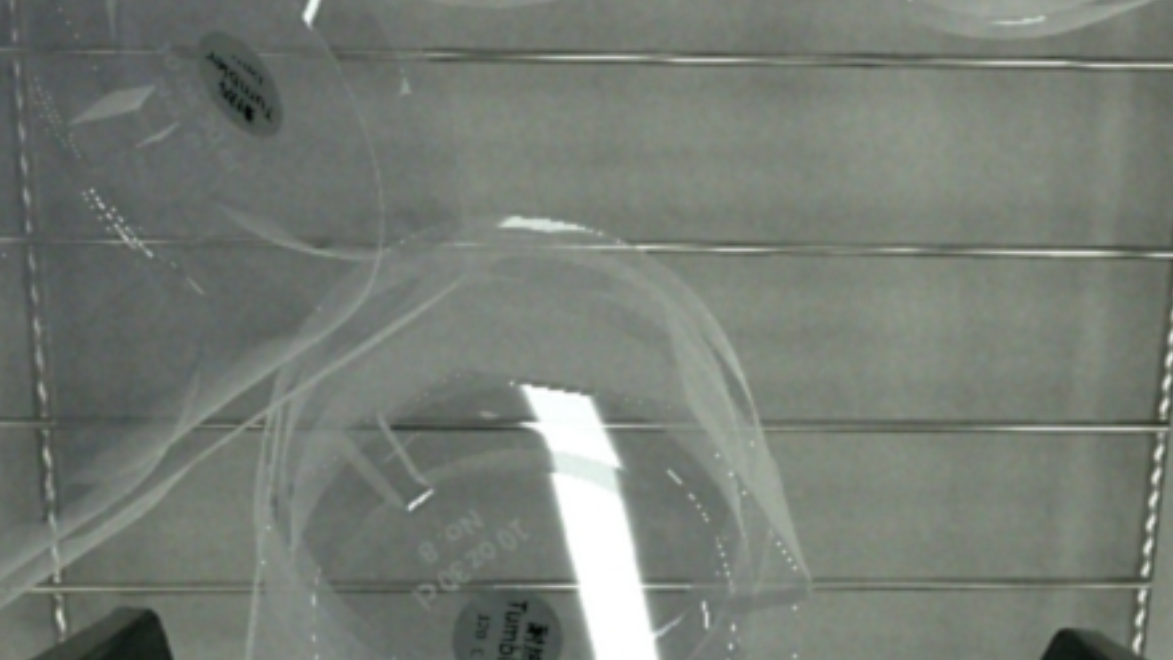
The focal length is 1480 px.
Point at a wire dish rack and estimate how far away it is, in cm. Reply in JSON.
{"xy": [1150, 522], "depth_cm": 26.3}
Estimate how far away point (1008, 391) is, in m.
0.281
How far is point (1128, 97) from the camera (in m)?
0.268
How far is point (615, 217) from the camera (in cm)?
27.1
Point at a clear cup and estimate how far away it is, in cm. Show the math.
Location: (476, 543)
Edges: (254, 523), (812, 593)
Apparent span = √((812 − 254)² + (593 − 523)²) = 562 px
Real span ≈ 6.2 cm
Distance from the camera = focal length × real span ÷ apparent span = 1480 × 6.2 ÷ 562 = 16.3 cm
